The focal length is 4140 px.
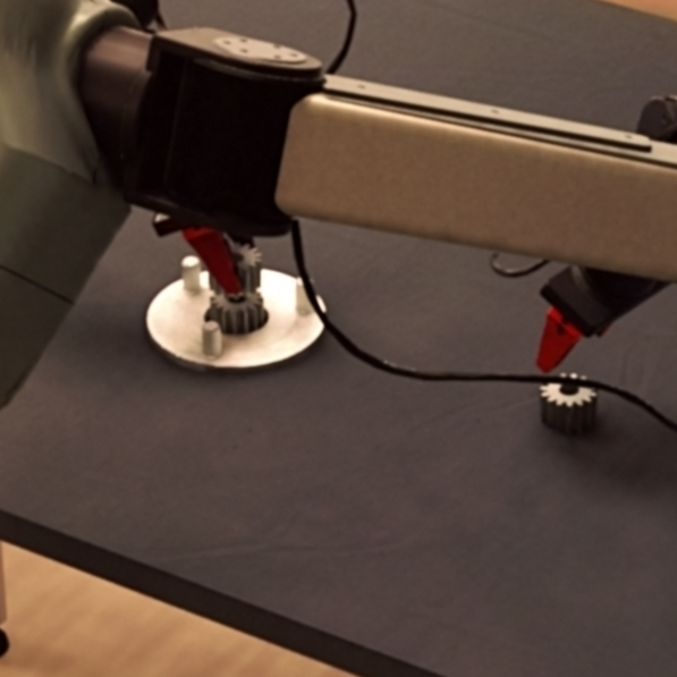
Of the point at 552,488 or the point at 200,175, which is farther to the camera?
the point at 552,488

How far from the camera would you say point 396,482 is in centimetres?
302.3

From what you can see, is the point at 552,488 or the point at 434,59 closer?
the point at 552,488

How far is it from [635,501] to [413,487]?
0.531 ft

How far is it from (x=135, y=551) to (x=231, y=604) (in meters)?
0.09

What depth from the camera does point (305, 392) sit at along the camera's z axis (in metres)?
3.12

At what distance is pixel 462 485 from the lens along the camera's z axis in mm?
3018

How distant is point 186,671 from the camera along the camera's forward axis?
428.4 centimetres

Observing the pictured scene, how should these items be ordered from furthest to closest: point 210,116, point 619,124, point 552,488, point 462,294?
point 619,124 > point 462,294 > point 552,488 > point 210,116

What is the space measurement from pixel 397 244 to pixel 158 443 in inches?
12.90

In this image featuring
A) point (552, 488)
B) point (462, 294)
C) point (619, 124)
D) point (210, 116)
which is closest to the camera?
point (210, 116)

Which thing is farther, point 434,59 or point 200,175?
point 434,59

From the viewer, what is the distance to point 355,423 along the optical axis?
308.6 cm

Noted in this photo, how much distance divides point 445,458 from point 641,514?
6.18 inches

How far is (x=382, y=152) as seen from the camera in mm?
2539

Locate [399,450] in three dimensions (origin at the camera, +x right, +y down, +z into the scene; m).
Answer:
(0.045, 0.083, 3.056)

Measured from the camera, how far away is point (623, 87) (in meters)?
3.50

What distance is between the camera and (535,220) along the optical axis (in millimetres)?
2558

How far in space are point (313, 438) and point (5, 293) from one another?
565mm

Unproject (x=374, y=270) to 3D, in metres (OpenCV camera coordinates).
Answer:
(0.029, -0.054, 3.262)

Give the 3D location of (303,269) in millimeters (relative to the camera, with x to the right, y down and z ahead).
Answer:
(-22, -43, 2584)

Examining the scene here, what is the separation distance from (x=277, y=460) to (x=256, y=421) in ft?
0.18

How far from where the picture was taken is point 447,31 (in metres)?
3.58
